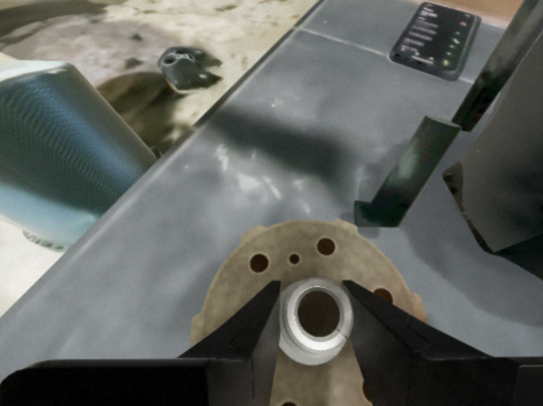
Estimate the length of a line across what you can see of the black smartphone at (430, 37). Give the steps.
Physical span: about 7.8 cm
Edge pixels: (405, 28), (470, 51)
Span in pixels = sqrt((470 - 405)^2 + (51 - 28)^2) = 69 px
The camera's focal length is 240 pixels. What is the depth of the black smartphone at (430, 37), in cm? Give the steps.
Distance = focal length * physical span / span in pixels = 240 * 7.8 / 69 = 27.1 cm
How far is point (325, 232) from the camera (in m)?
0.127
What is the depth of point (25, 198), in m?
0.220
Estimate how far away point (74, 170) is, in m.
0.222
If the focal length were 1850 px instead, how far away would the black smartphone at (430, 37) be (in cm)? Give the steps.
Distance = focal length * physical span / span in pixels = 1850 * 7.8 / 69 = 209.1 cm
